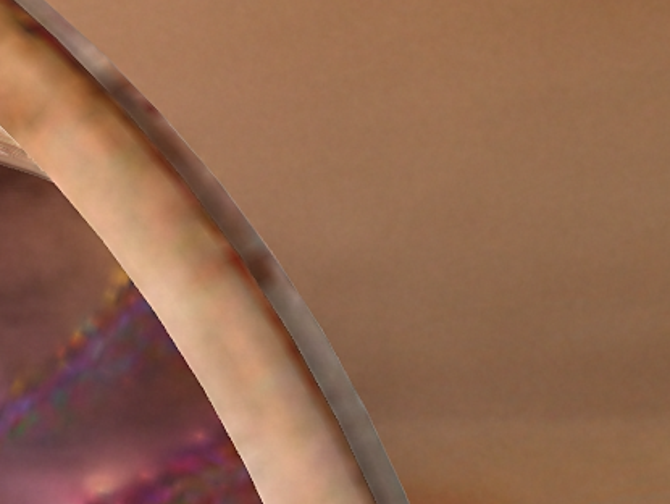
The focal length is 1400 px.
Input: closer to camera: the spot at pixel (556, 46) or the spot at pixel (75, 498)?
Output: spot at pixel (75, 498)
Input: Tell me the distance between the spot at pixel (338, 128) and the spot at pixel (464, 322). Answer in centimetres. Number only.
Output: 4.7
Input: Tell me how far into the scene the spot at pixel (338, 128) sits, measured from the camera. Answer in centimetres. Number only.
Output: 28.3
Input: I'd like the distance from the camera to the spot at pixel (394, 92). Answer in centimetres. Number only.
Output: 28.4
Input: Which of the two, the spot at pixel (204, 453) or the spot at pixel (594, 495), is further from the camera?
Output: spot at pixel (594, 495)
Input: What's the straight distance from the spot at pixel (556, 46) over to the spot at pixel (75, 498)? Answer in centimetres. Number only.
Output: 13.8
